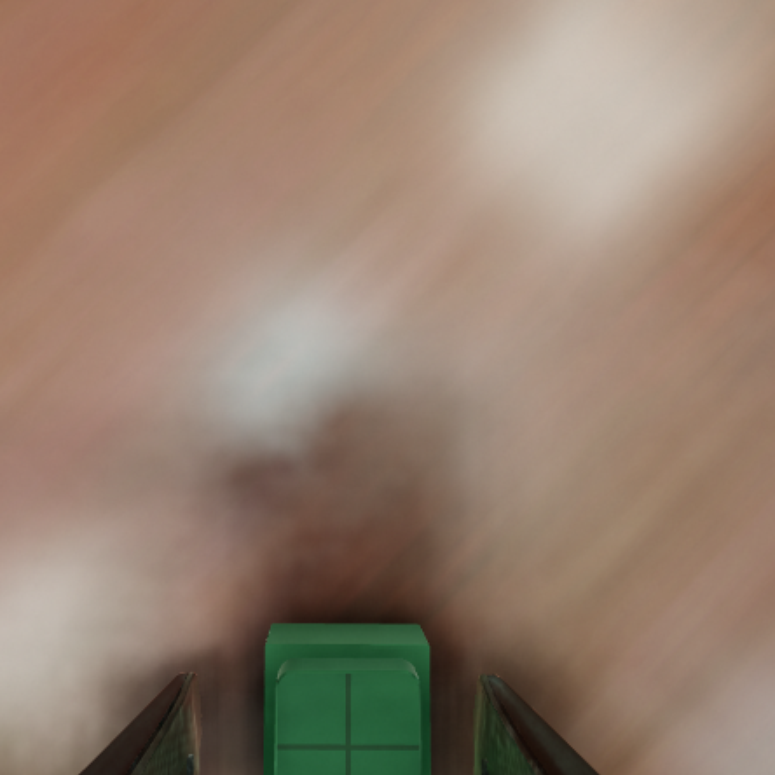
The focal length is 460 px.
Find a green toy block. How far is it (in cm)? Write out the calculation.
Pixel: (358, 767)
Endpoints: (263, 722), (429, 722)
Size in the image = 429 - 263 = 166 px
Physical size ≈ 3.1 cm
Distance from the camera = focal length * physical size / size in the image = 460 * 3.1 / 166 = 8.6 cm
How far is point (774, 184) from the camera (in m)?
0.103
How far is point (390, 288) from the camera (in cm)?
10.1
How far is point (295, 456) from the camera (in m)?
0.099
